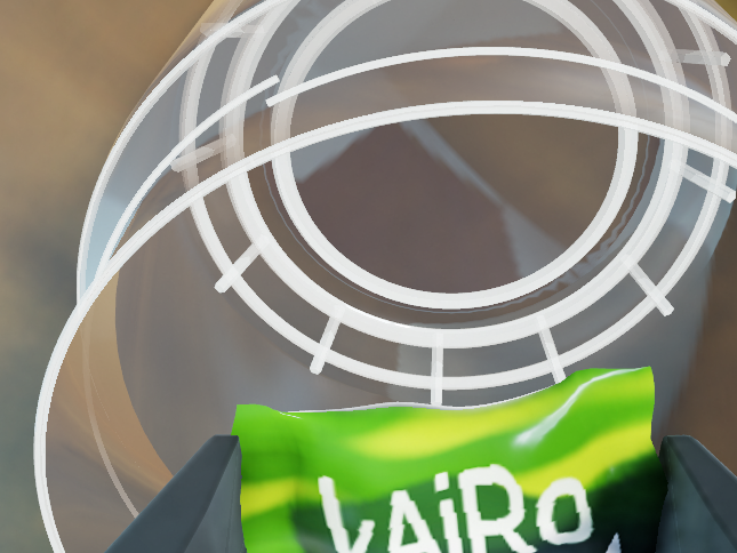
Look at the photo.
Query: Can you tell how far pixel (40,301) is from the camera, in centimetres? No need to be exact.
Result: Pixel (40,301) has a depth from the camera of 18 centimetres.
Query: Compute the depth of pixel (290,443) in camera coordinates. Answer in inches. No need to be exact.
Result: Pixel (290,443) has a depth from the camera of 4 inches.
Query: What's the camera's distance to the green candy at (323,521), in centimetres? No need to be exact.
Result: The z-distance from the camera to the green candy at (323,521) is 10 centimetres.
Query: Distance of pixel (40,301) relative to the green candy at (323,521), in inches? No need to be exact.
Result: Pixel (40,301) lies at a distance from the green candy at (323,521) of about 4 inches.
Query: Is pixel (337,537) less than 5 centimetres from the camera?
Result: No.
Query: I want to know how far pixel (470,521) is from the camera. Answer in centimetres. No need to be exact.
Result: From the viewpoint of this photo, pixel (470,521) is 10 centimetres away.
